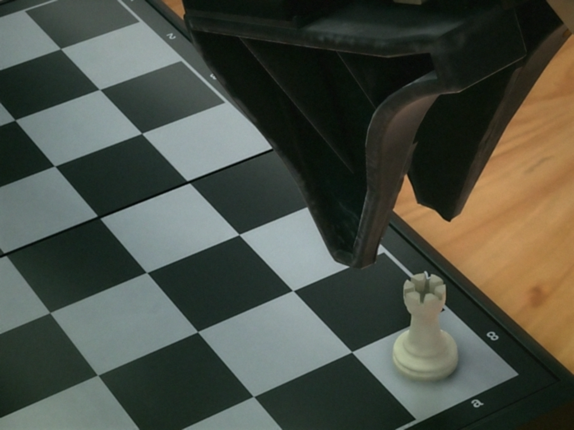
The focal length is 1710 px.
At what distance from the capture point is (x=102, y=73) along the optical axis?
0.595 metres

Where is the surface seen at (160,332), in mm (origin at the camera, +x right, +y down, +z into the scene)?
(-36, 34, 487)

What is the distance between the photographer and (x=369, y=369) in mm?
471

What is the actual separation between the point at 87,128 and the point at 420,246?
0.127 meters

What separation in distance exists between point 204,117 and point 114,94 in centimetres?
3.5

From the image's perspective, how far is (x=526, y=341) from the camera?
0.476m

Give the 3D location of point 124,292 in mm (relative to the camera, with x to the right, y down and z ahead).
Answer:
(-48, 23, 502)

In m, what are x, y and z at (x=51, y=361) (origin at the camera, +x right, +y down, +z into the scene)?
(-0.066, 0.041, 0.480)

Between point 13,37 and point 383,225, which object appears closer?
point 383,225

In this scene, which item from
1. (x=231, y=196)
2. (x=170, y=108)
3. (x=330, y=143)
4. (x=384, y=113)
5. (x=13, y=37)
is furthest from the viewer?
(x=13, y=37)

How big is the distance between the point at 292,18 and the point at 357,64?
18 millimetres

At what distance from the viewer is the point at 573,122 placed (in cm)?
58.6

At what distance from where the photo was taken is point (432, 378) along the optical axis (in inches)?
18.30

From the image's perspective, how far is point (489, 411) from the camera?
45.6cm

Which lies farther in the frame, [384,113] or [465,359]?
[465,359]

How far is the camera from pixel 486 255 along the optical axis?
0.534 meters

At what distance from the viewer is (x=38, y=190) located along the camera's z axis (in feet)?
1.782

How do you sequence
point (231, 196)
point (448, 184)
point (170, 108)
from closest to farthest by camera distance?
point (448, 184) → point (231, 196) → point (170, 108)

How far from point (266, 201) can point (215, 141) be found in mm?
37

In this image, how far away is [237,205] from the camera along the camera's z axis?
0.532m

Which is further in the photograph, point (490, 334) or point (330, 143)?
point (490, 334)

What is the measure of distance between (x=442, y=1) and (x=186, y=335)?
17.9 centimetres

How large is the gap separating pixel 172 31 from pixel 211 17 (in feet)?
0.706
